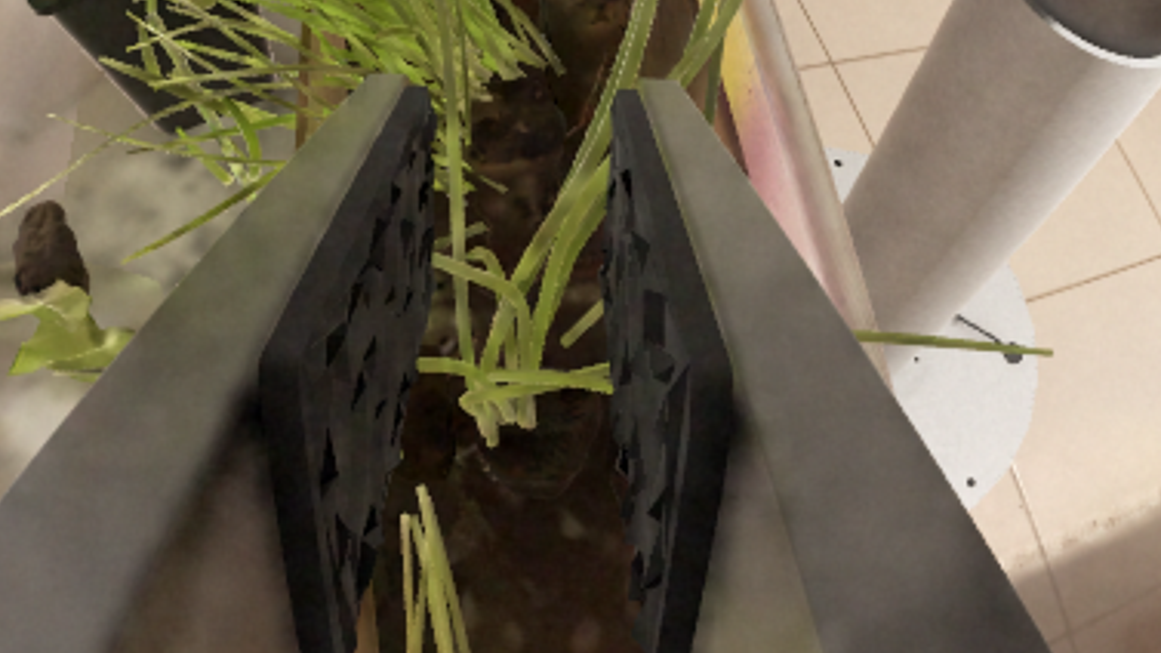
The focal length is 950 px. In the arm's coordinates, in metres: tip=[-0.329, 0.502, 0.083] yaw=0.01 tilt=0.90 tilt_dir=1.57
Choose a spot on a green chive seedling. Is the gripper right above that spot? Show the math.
Green chive seedling: pixel (537, 438)
Where the gripper would land: (522, 518)
Gap right in the picture ≈ 0.003 m
Gap up in the picture ≈ 0.010 m
Picture right, in the arm's axes = (cos(yaw), sin(yaw)) = (cos(0.01), sin(0.01)) = (1.000, 0.010)
Picture up, in the arm's axes = (-sin(yaw), cos(yaw)) = (-0.010, 1.000)
Move = gap right × picture right + gap up × picture up = 0.003 × (1.000, 0.010) + 0.010 × (-0.010, 1.000) = (0.003, 0.010) m
Goal = tip + move = (-0.329, 0.502) + (0.003, 0.010) = (-0.326, 0.512) m
Distance to move = √(0.003² + 0.010²) = 0.010 m
Lined up (within 0.02 m)? 0.010 < 0.02, so yes
